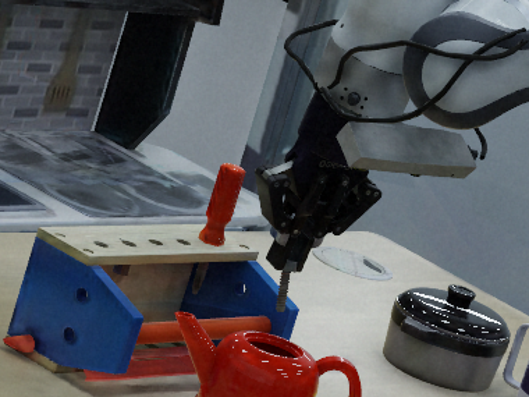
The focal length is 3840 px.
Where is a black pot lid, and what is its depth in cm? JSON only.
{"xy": [437, 305], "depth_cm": 393.4}
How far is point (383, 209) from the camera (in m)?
4.945
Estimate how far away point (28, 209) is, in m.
4.284
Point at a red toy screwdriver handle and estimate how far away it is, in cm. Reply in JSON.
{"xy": [216, 206], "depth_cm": 370.2}
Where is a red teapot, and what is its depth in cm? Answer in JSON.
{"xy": [237, 393], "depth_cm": 351.1}
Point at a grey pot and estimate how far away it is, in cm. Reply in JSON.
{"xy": [416, 343], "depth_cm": 391.8}
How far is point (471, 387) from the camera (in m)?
3.936
